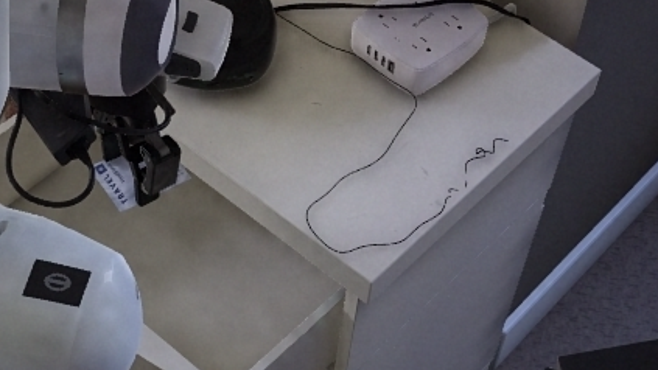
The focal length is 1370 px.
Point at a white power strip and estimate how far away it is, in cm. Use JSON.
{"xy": [425, 53], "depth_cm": 132.5}
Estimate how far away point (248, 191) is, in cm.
128.6
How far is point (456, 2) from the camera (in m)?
1.350
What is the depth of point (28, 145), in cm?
146.6
